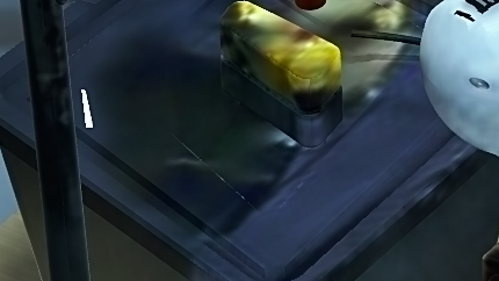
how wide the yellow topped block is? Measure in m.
0.07 metres wide.

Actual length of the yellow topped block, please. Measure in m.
About 0.10 metres, I think.

